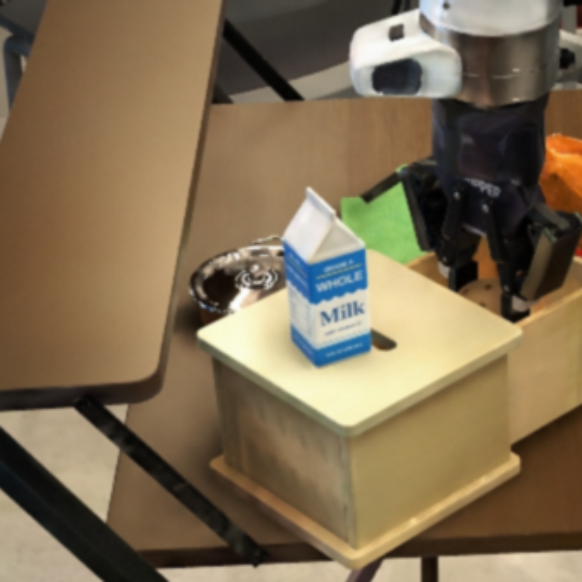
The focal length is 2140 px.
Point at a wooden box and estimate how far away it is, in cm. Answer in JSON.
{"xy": [359, 473], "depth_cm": 129.7}
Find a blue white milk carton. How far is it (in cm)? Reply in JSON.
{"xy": [343, 290], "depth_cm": 129.3}
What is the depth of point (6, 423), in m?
2.72
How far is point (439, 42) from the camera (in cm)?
130.2
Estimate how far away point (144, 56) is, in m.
1.67
